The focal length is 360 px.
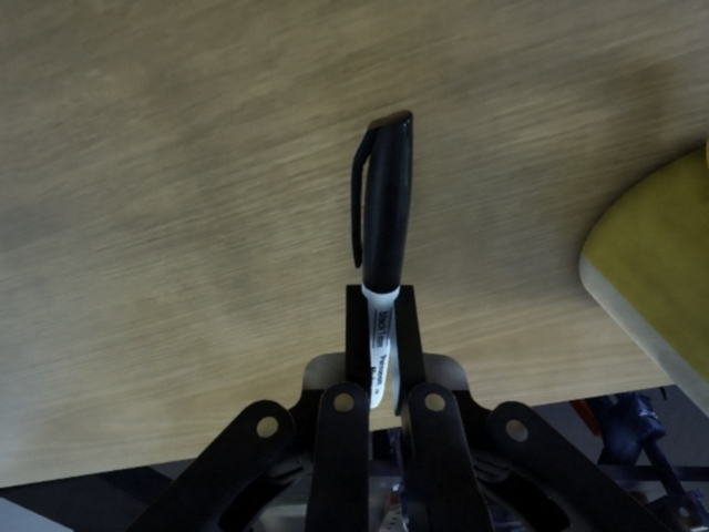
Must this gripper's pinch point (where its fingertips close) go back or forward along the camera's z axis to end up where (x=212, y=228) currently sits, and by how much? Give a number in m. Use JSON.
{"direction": "forward", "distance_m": 0.039}

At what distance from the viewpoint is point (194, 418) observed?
0.30m

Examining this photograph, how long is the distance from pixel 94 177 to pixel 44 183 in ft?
0.07

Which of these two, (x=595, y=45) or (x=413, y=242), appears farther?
(x=413, y=242)

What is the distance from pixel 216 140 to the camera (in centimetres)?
14.0

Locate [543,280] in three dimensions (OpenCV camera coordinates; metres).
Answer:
(0.102, 0.008, 0.194)

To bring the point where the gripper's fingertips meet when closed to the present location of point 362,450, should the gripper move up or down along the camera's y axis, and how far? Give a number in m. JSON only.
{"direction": "down", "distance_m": 0.027}

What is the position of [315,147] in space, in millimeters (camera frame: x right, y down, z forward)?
(-16, -47, 143)

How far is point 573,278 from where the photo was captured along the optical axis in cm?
19.3

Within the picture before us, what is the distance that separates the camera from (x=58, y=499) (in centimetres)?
110.2

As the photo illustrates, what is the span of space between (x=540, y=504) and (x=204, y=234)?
0.16 metres

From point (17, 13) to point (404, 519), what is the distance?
1.349 ft

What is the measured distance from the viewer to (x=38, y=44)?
11.8cm

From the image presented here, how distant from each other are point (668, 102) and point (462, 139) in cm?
7.4

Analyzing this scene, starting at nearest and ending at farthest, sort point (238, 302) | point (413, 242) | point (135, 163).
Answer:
point (135, 163), point (413, 242), point (238, 302)

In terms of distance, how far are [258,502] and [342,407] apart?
3.5 cm

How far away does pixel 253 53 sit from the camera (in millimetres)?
120

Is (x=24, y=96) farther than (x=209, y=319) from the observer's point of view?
No

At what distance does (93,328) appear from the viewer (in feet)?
0.72

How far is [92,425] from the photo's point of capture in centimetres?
31.0

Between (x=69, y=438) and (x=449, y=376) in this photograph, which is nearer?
(x=449, y=376)

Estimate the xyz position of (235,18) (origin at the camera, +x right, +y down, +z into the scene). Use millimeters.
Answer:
(-38, -78, 114)

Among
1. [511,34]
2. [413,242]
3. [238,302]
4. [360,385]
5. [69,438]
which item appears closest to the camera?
[360,385]

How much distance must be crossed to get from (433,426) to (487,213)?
110 millimetres

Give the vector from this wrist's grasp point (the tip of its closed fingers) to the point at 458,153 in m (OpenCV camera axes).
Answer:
(0.033, -0.059, 0.014)

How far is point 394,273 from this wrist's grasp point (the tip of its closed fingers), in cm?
2.6

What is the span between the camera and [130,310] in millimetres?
209
